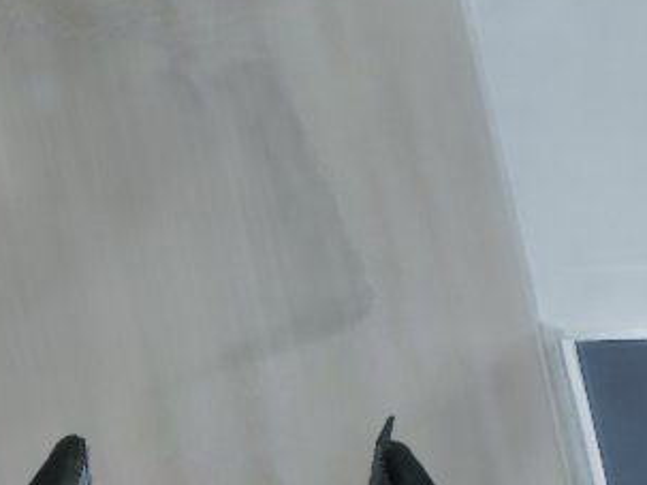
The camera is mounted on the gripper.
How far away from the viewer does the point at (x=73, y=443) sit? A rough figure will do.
Approximately 9 centimetres.
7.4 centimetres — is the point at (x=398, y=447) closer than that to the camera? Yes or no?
No.
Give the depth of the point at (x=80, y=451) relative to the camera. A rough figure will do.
Approximately 9 centimetres.
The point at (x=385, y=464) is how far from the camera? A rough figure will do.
Approximately 10 centimetres.
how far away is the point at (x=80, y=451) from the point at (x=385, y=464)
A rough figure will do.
Approximately 4 centimetres.
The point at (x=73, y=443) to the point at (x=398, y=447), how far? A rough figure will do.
Approximately 4 centimetres.
